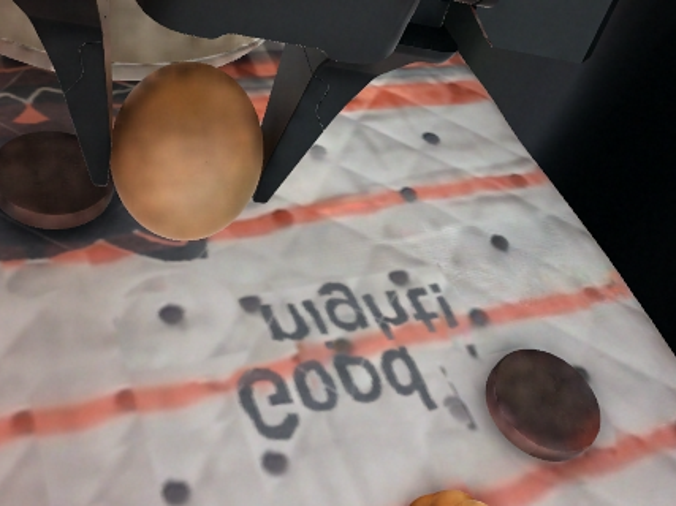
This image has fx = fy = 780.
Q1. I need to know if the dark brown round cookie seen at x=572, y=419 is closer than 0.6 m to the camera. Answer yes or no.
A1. yes

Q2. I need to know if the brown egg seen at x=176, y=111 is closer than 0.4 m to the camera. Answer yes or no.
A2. yes

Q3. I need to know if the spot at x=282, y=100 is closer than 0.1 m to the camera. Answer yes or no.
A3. no

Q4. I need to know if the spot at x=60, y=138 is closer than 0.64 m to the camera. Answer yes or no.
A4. yes

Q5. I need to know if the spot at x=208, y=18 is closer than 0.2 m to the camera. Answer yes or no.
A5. yes

